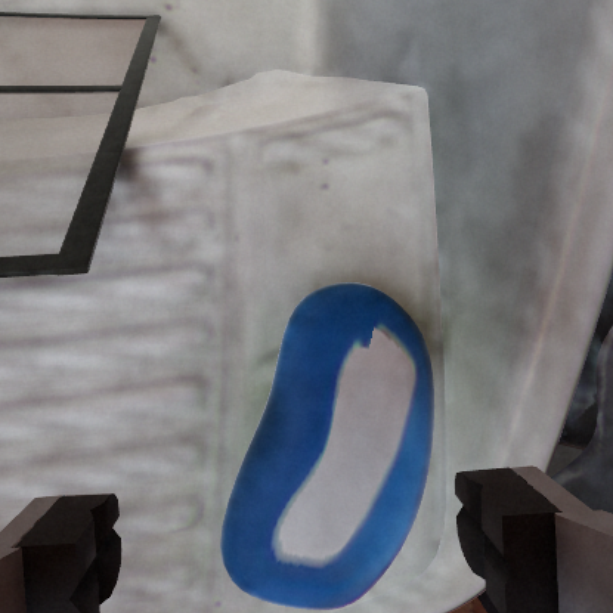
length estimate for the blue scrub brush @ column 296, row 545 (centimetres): 10.0
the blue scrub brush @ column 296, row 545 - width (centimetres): 5.8
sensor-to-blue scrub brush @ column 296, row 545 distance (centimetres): 12.5
